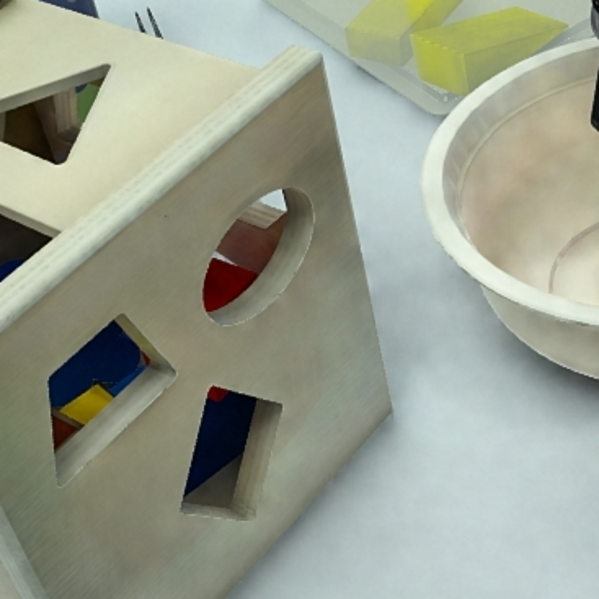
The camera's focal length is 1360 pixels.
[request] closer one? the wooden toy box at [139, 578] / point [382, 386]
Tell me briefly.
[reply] It's the wooden toy box at [139, 578].
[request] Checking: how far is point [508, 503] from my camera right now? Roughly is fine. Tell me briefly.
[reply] It's 0.42 m away.
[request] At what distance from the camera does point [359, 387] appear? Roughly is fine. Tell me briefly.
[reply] Roughly 0.43 m from the viewpoint.
